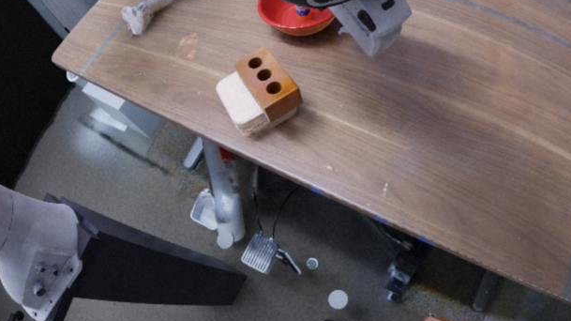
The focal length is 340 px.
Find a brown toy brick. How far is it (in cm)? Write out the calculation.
Location: (277, 83)
Edges: (251, 95), (285, 71)
Size in the image = sqrt((285 - 251)**2 + (95 - 71)**2) = 42 px
Physical size ~ 5.8 cm
Depth = focal length * physical size / size in the image = 340 * 5.8 / 42 = 47.0 cm
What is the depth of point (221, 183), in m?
1.127
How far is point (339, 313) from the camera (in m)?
1.195
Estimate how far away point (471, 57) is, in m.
0.528
